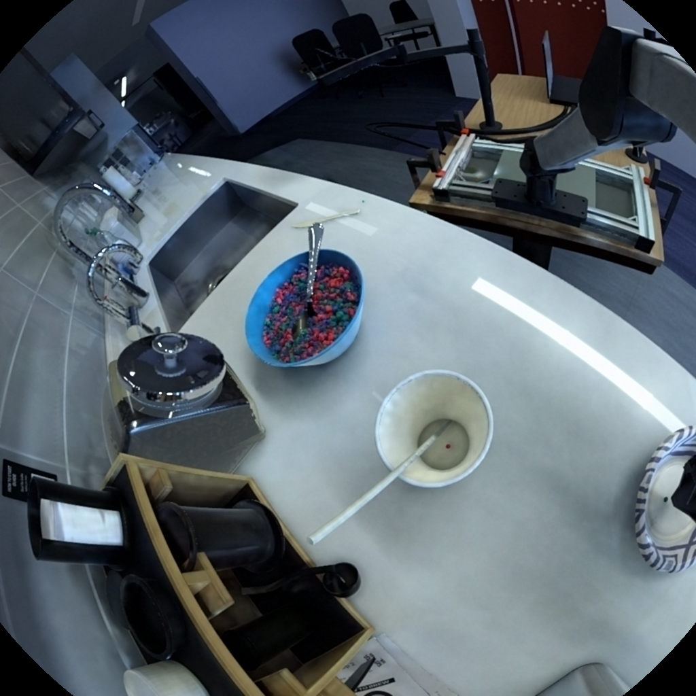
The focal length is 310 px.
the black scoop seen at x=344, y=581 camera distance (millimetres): 270
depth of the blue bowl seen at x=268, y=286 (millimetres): 435
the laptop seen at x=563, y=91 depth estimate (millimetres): 637
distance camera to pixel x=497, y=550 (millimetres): 234
